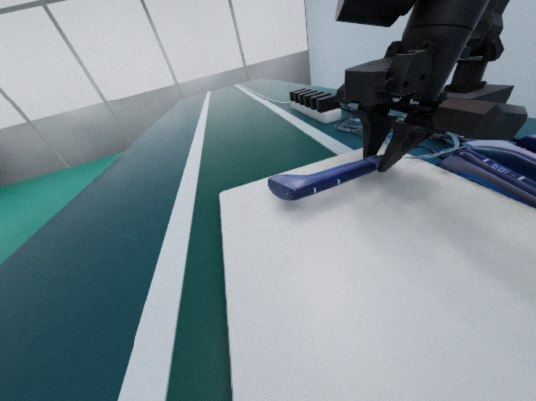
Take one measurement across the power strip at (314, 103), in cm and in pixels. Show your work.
Real size ≈ 9.2 cm
Endpoints: (312, 118), (317, 91)
Apparent size = sqrt((317 - 312)^2 + (118 - 91)^2) = 27 px
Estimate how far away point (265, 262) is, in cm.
21.0
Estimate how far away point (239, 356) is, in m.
0.15
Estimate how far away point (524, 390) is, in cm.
10.7
